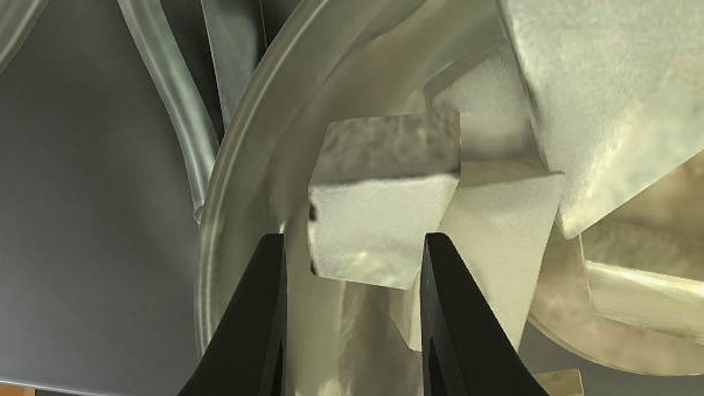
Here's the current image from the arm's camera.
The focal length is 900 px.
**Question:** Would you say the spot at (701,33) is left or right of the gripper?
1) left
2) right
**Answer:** 2

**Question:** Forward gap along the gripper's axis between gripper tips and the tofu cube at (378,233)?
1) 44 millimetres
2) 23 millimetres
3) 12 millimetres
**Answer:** 2

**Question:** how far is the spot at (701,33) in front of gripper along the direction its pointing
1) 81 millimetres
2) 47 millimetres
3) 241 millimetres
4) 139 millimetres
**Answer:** 2

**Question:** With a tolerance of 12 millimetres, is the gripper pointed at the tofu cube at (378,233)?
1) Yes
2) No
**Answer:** 2

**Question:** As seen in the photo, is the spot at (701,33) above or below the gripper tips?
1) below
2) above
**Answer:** 2

